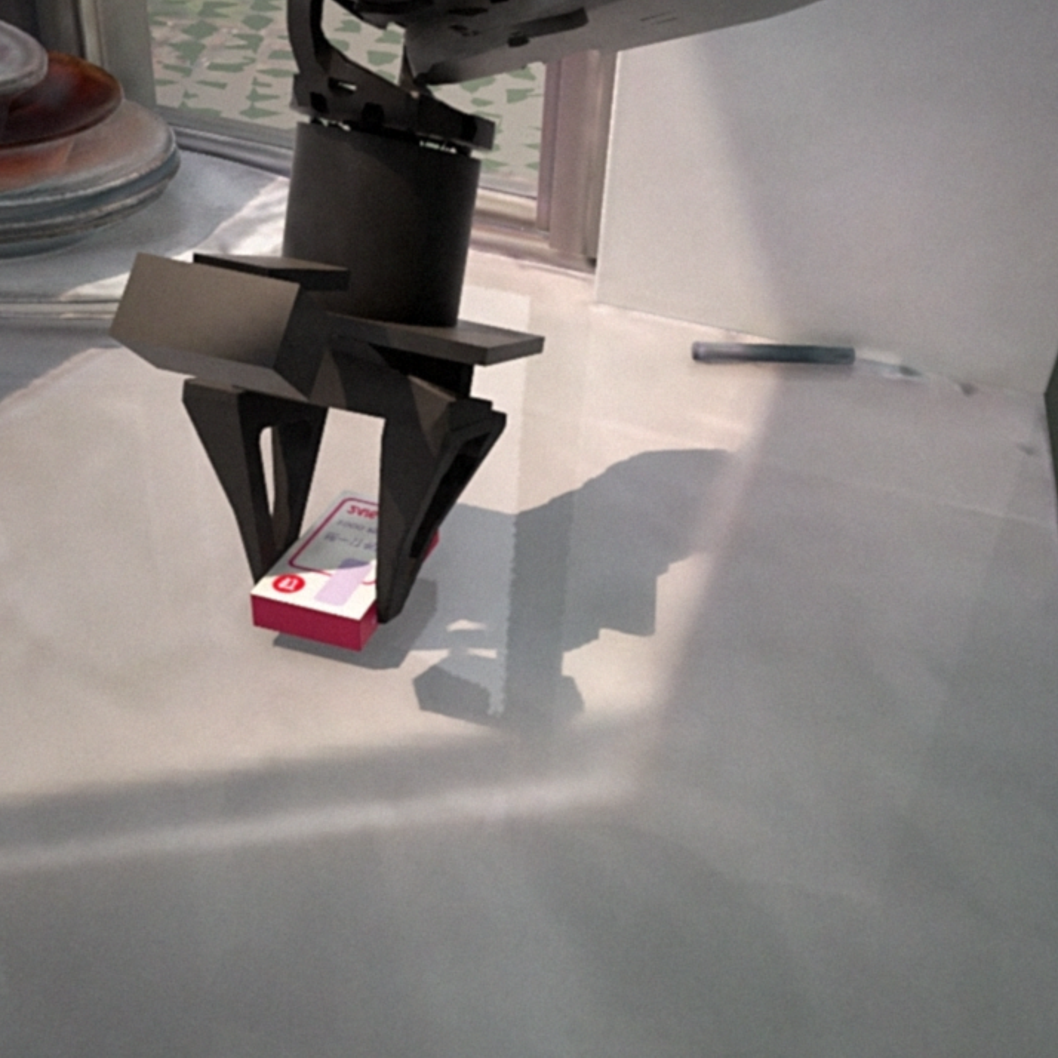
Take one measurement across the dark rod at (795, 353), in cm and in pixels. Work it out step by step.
Physical size ≈ 9.3 cm
Edge pixels: (690, 350), (854, 356)
Size in pixels = sqrt((854 - 690)^2 + (356 - 350)^2) = 164 px
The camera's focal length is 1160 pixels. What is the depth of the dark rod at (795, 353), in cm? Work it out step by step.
Distance from the camera = focal length * physical size / size in pixels = 1160 * 9.3 / 164 = 65.8 cm
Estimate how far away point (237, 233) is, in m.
0.644
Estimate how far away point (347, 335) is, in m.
0.344
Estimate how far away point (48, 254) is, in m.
0.590
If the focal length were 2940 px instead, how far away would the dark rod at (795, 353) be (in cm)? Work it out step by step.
Distance from the camera = focal length * physical size / size in pixels = 2940 * 9.3 / 164 = 166.7 cm
